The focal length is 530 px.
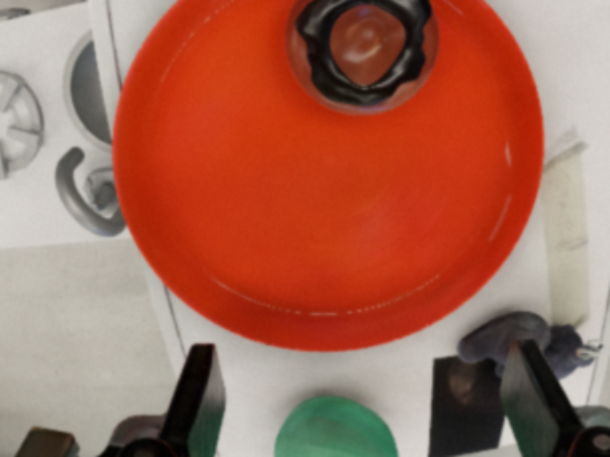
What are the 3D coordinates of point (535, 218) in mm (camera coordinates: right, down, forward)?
(114, -3, 245)

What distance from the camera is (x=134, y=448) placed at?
97 millimetres

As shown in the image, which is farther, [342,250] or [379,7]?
[342,250]

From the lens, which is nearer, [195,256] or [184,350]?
[195,256]

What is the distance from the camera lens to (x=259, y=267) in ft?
0.823

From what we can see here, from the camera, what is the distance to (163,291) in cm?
25.7

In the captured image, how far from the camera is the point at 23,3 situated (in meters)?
0.933

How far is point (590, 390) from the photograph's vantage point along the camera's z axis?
297 mm

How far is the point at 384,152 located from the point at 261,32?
7.3 centimetres

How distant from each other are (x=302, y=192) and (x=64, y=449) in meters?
0.162

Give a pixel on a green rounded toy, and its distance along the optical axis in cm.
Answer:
(353, 448), 24.9 cm

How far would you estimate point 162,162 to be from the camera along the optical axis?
229 millimetres

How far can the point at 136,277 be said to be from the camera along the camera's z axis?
120.1 cm

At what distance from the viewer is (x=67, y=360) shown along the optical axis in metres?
1.313

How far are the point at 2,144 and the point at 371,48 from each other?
1.909 ft

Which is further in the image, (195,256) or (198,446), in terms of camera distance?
(195,256)

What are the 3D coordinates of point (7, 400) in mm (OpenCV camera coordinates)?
(-901, 540, 1391)

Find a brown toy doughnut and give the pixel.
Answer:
(376, 55)

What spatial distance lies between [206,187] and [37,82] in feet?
1.551
